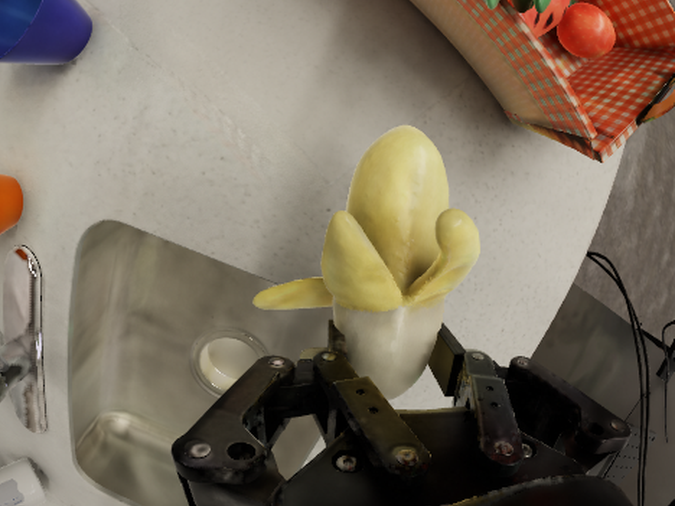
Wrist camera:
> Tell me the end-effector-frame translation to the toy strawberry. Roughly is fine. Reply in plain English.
Getting the fingertips onto the toy strawberry requires moving 15 cm to the right, 20 cm up and 4 cm forward.
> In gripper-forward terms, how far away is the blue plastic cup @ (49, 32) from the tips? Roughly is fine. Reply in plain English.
Only counting the approach direction, the blue plastic cup @ (49, 32) is forward of the fingertip plane by 2 cm.
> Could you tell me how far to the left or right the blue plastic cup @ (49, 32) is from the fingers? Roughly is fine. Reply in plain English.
The horizontal offset in the image from the tool tip to the blue plastic cup @ (49, 32) is 22 cm to the left.
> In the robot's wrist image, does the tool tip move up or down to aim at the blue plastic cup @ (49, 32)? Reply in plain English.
Judging by the wrist camera, the tool tip reaches alignment with the blue plastic cup @ (49, 32) by moving up.
